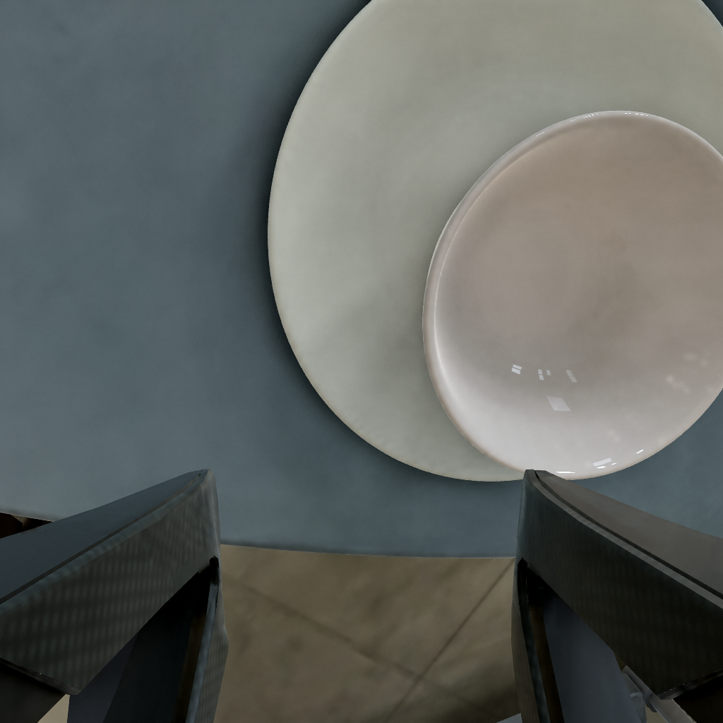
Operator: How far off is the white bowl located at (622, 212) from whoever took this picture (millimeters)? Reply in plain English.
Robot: Measured from the camera, the white bowl located at (622, 212) is 269 millimetres away.
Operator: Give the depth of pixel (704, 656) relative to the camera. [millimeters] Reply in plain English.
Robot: In camera coordinates, pixel (704, 656) has a depth of 48 millimetres.
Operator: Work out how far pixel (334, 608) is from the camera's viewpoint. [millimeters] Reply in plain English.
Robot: Pixel (334, 608) lies at roughly 1215 millimetres from the camera.
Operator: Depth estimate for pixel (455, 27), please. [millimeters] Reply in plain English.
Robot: From where the picture was taken, pixel (455, 27) is about 248 millimetres away.
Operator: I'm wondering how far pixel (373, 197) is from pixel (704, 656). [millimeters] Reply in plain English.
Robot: distance from pixel (704, 656) to pixel (373, 197) is roughly 227 millimetres
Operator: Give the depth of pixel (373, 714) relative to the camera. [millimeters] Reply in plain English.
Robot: The distance from the camera to pixel (373, 714) is 1295 millimetres.
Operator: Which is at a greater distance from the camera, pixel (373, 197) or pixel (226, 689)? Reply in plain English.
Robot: Between pixel (373, 197) and pixel (226, 689), the more distant from the lens is pixel (226, 689).
